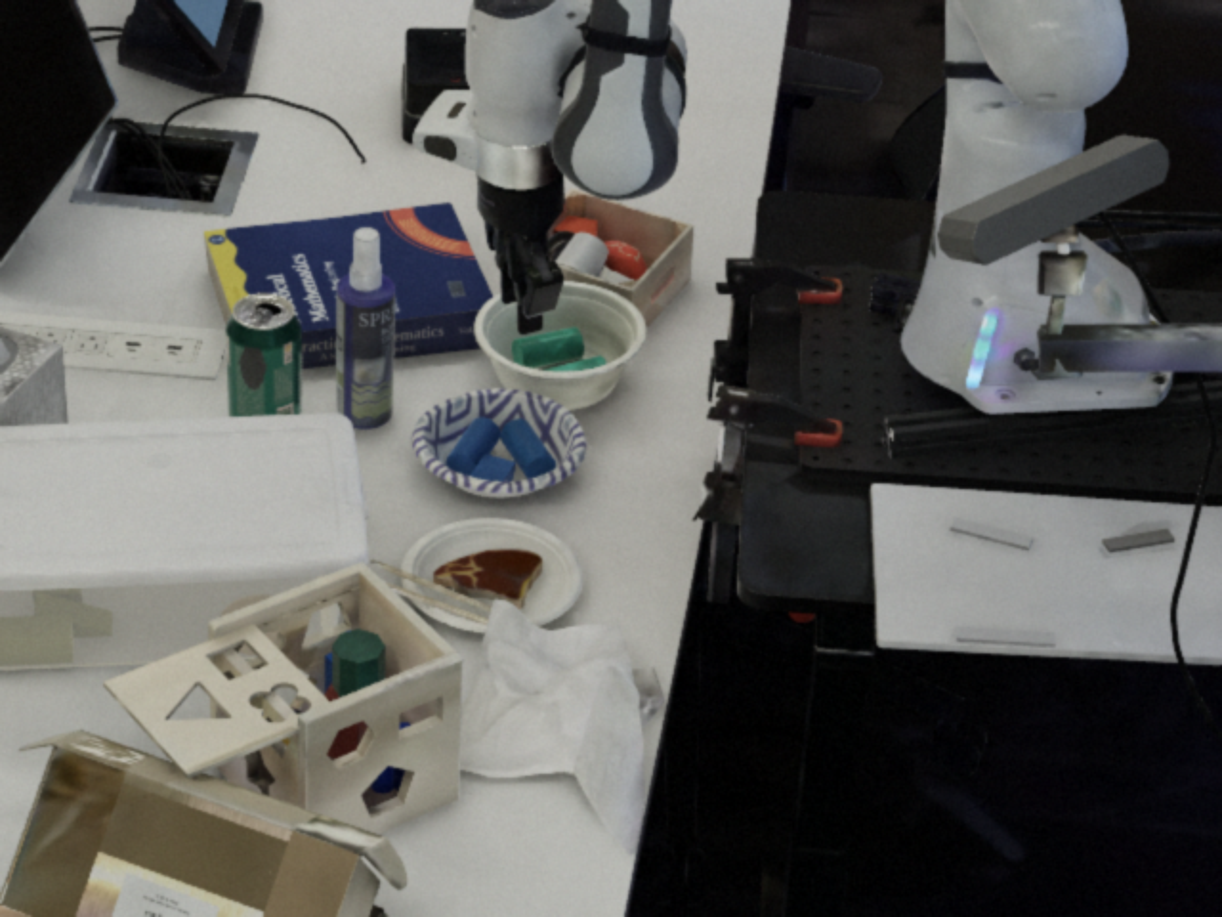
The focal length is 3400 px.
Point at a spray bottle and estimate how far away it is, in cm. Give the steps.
Position in the image: (373, 346)
Edges: (336, 351), (392, 351)
Apparent size = 392 − 336 = 56 px
Real size ≈ 5.0 cm
Distance = focal length × real size ÷ apparent size = 3400 × 5.0 ÷ 56 = 303.6 cm
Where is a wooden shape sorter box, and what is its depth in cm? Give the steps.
Position in the image: (436, 776)
Edges: (185, 775), (459, 655)
Apparent size = √((459 − 185)² + (775 − 655)²) = 299 px
Real size ≈ 23.2 cm
Distance = focal length × real size ÷ apparent size = 3400 × 23.2 ÷ 299 = 263.8 cm
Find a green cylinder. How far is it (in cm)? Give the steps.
Position in the image: (554, 344)
Edges: (513, 355), (582, 341)
Apparent size = √((582 − 513)² + (355 − 341)²) = 70 px
Real size ≈ 6.4 cm
Distance = focal length × real size ÷ apparent size = 3400 × 6.4 ÷ 70 = 310.9 cm
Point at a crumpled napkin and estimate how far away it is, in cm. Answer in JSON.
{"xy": [545, 694], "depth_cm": 268.5}
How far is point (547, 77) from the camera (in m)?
2.732
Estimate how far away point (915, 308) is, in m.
2.804
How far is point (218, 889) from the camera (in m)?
2.405
